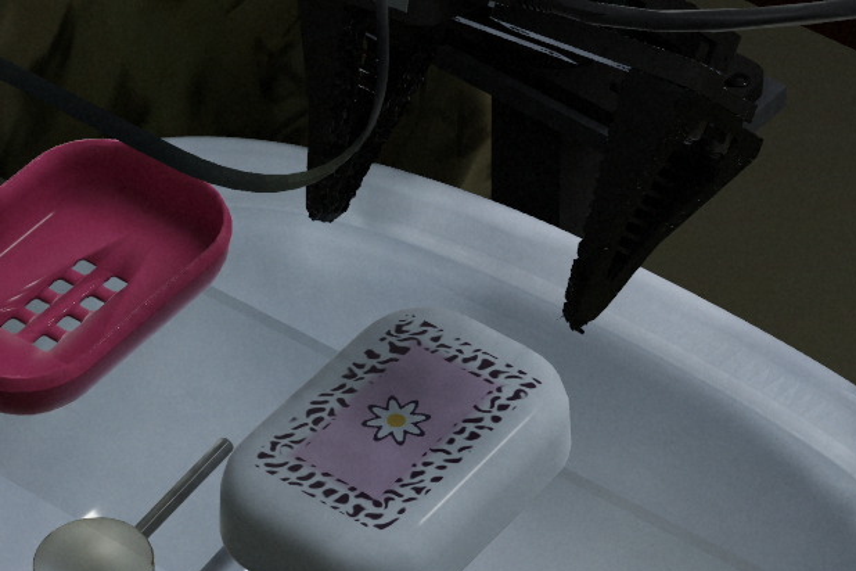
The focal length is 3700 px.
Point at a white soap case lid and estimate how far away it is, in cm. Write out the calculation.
Pixel: (420, 489)
Edges: (309, 378), (481, 551)
Size in pixels = √((481 − 309)² + (551 − 378)²) = 244 px
Physical size ≈ 8.0 cm
Distance = focal length × physical size / size in pixels = 3700 × 8.0 / 244 = 121.3 cm
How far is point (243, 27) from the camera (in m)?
1.831
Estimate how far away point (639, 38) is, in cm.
110.1
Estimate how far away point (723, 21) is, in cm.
104.2
